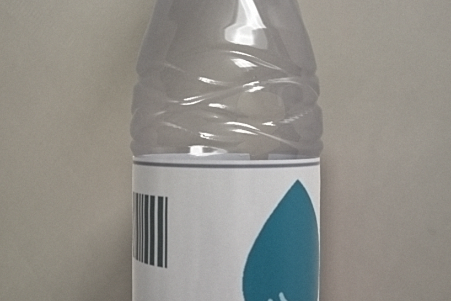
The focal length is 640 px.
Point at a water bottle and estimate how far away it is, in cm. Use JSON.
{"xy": [210, 15], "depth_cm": 18.7}
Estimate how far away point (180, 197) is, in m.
0.18
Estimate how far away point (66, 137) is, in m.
0.28
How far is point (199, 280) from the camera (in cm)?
18.3
